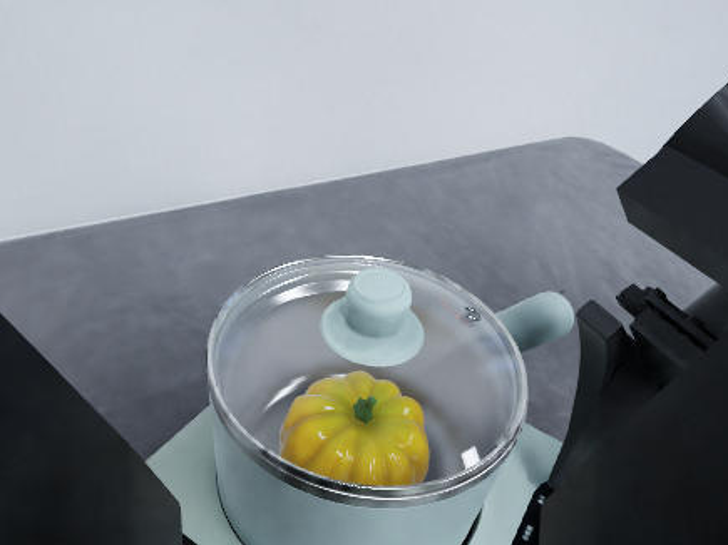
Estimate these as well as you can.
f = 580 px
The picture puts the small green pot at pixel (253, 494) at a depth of 25.4 cm.
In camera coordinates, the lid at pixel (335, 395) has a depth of 24.5 cm.
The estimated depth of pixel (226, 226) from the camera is 61.2 cm.
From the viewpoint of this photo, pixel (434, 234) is 65.3 cm away.
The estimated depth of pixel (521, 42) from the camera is 77.3 cm.
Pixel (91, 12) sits 48.0 cm from the camera.
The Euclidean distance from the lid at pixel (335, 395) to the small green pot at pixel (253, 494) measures 6.0 cm.
